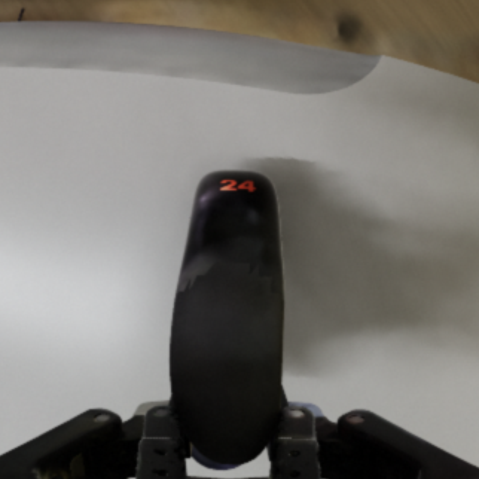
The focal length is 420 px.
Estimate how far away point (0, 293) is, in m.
0.230
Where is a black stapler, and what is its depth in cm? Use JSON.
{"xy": [223, 304], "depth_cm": 14.2}
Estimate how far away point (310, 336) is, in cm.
23.1
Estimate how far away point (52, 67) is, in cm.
21.7
